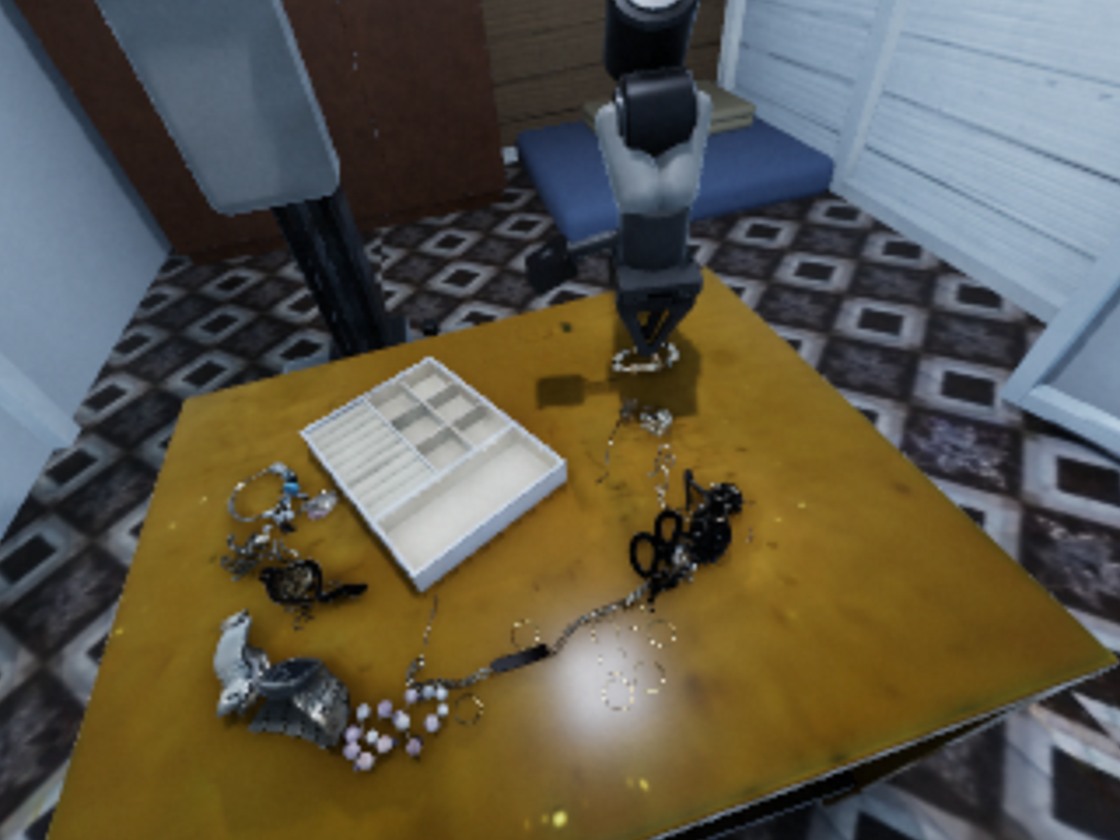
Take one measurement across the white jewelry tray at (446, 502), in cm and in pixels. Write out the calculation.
True size ≈ 15.7 cm
Opposite edges: (361, 512), (496, 407)
Size in the image = √((496 - 361)² + (512 - 407)²) = 171 px
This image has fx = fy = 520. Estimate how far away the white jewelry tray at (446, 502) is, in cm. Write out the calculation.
Depth = focal length · true size / size in the image = 520 · 15.7 / 171 = 47.7 cm
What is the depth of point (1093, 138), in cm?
111.7
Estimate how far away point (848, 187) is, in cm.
175.6
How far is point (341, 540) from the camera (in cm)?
44.4
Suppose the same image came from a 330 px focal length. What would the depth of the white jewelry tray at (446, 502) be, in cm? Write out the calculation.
Depth = focal length · true size / size in the image = 330 · 15.7 / 171 = 30.3 cm
